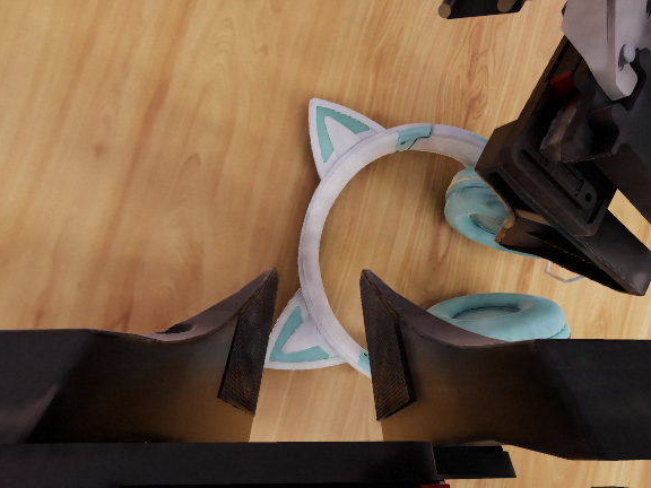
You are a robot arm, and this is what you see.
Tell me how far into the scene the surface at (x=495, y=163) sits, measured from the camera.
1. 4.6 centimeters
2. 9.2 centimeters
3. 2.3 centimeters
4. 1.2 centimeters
2
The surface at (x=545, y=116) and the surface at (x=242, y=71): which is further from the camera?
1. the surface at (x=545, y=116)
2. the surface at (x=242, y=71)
2
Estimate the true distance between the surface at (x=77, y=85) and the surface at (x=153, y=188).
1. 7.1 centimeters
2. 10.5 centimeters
1
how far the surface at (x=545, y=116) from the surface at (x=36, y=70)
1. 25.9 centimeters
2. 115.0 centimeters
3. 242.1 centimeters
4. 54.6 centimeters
1
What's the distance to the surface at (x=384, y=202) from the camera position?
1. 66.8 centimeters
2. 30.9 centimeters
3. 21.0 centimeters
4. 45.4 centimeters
3
